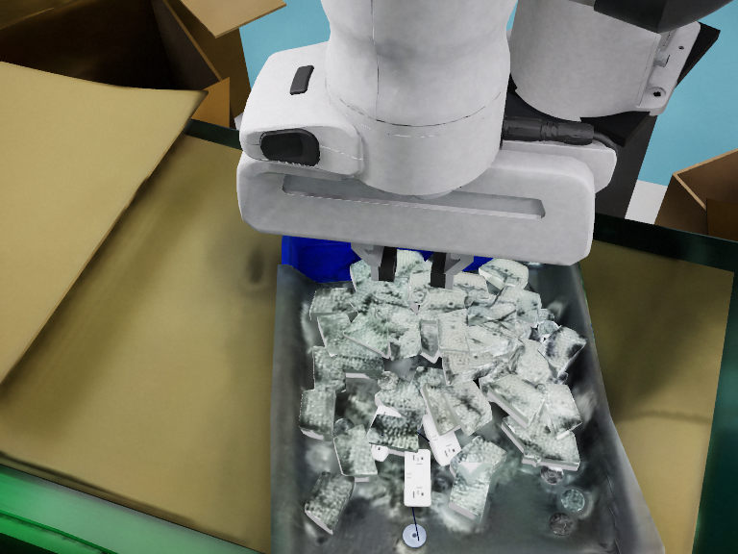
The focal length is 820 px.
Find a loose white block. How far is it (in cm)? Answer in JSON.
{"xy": [516, 399], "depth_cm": 59.2}
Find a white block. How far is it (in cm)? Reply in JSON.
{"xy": [414, 483], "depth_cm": 57.5}
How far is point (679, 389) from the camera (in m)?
0.630
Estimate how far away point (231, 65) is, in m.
1.789
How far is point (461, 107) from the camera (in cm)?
36.5
